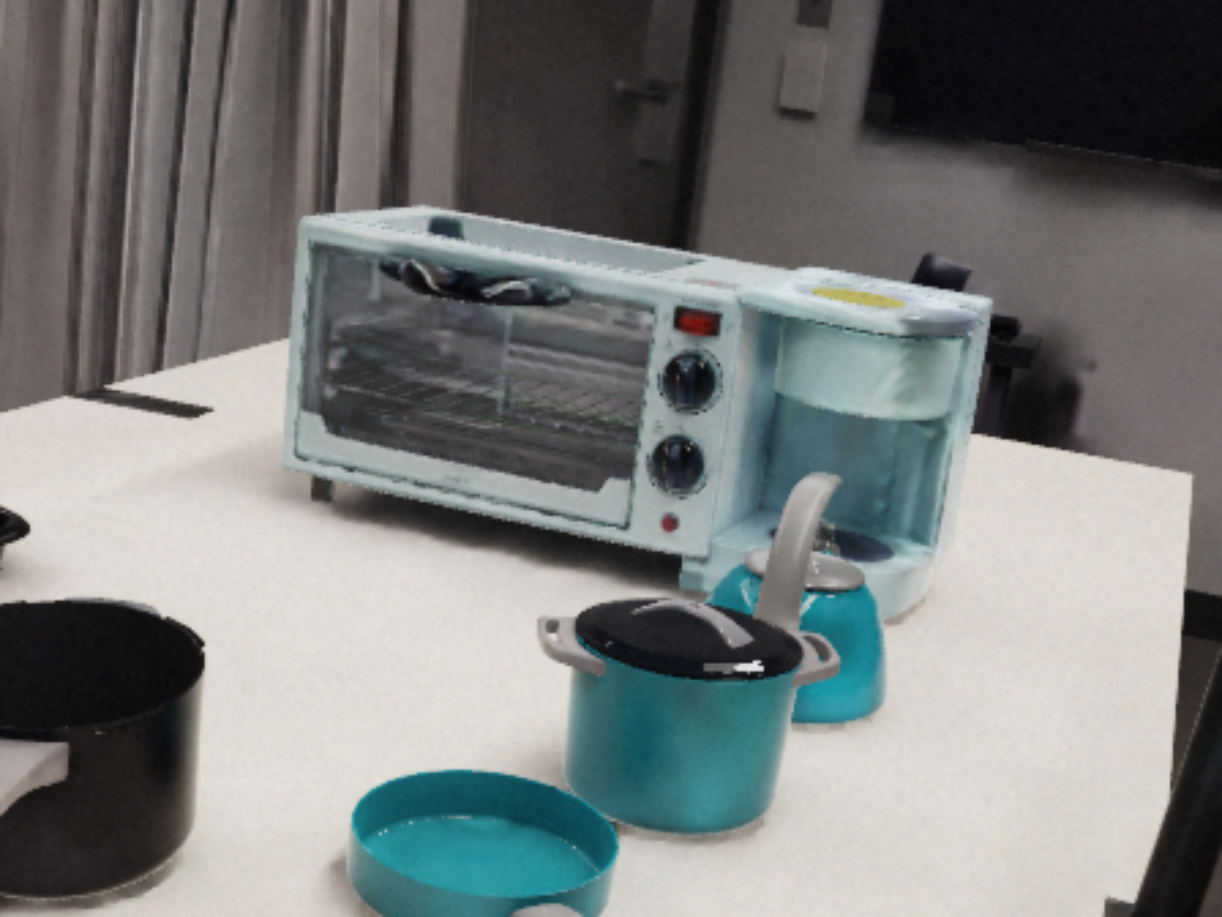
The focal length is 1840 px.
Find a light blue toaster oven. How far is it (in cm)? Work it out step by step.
Position in the image: (478, 320)
Edges: (289, 356), (965, 462)
Size in the image = sqrt((965 - 289)**2 + (462 - 356)**2) = 684 px
Real size ~ 46.7 cm
Depth = focal length * real size / size in the image = 1840 * 46.7 / 684 = 125.6 cm
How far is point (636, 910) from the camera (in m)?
0.79
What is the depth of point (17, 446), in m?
1.35
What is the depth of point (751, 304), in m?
1.16
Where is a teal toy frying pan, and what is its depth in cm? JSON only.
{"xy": [497, 877], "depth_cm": 79.1}
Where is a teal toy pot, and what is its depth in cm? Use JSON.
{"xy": [634, 716], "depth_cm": 84.2}
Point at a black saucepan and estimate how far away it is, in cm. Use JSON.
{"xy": [72, 700], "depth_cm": 80.1}
